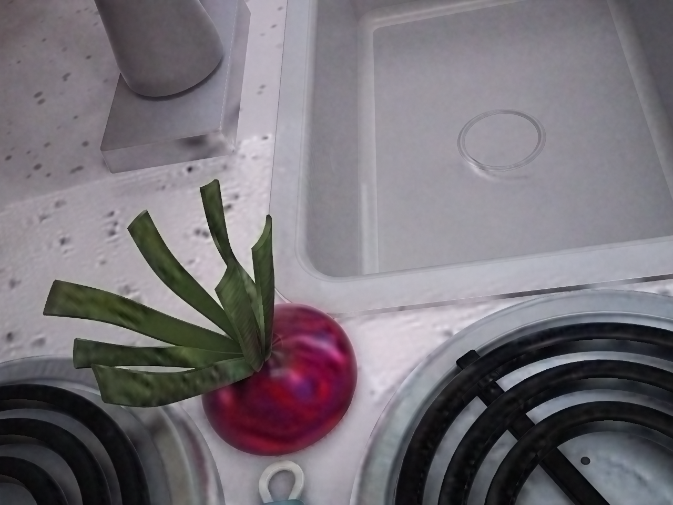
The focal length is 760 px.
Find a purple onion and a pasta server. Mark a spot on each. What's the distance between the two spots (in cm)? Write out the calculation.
Purple onion: at (267, 359), depth: about 21.2 cm
Pasta server: at (298, 484), depth: about 20.4 cm
Gap in the image plane: about 3.4 cm
Depth gap = 21.2 - 20.4 = 0.8 cm
Total distance = sqrt(gap in the image plane^2 + depth gap^2) = sqrt(3.4^2 + 0.8^2) = 3.5 cm
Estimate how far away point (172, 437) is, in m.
0.215
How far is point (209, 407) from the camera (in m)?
0.221
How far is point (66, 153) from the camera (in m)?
0.319
